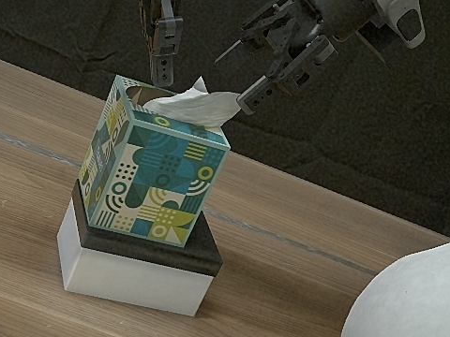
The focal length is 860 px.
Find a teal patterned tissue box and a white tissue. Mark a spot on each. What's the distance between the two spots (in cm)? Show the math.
Teal patterned tissue box: pixel (128, 194), depth ~ 90.3 cm
White tissue: pixel (203, 113), depth ~ 90.4 cm
Offset across the image ~ 11.5 cm
Depth offset = 90.4 - 90.3 = 0.1 cm
Total distance = sqrt(offset across the image**2 + depth offset**2) = sqrt(11.5**2 + 0.1**2) = 11.5 cm
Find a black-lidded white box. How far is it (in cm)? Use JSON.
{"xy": [200, 246], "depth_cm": 98.1}
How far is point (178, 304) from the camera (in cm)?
99.5
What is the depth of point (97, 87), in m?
1.438
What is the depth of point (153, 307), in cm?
99.0
